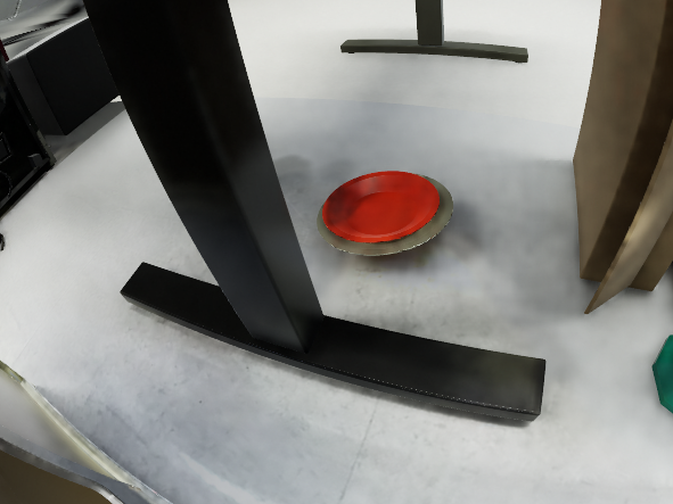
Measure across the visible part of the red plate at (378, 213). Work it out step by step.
Actual size ≈ 17.7 cm
Edge pixels: (323, 218), (438, 195)
Size in pixels = √((438 - 323)² + (218 - 195)²) = 117 px
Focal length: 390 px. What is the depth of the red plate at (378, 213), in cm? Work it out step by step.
Depth = focal length · actual size / size in pixels = 390 · 17.7 / 117 = 59.0 cm
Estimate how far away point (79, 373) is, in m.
0.46
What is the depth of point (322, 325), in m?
0.45
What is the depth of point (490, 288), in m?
0.50
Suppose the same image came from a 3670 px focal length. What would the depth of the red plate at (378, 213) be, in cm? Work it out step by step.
Depth = focal length · actual size / size in pixels = 3670 · 17.7 / 117 = 555.2 cm
